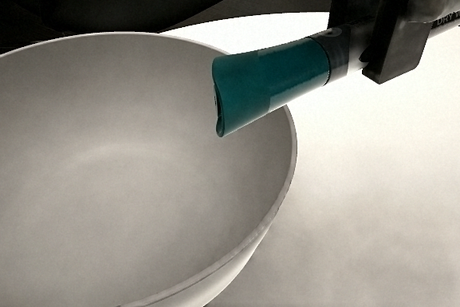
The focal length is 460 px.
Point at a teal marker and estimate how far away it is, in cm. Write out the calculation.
Position in the image: (340, 49)
Edge pixels: (340, 24), (357, 70)
Apparent size = sqrt((357 - 340)^2 + (70 - 24)^2) = 49 px
Physical size: about 1.6 cm
Depth = focal length * physical size / apparent size = 460 * 1.6 / 49 = 15.0 cm
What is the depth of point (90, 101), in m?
0.271
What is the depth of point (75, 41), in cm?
25.3
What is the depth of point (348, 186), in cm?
27.1
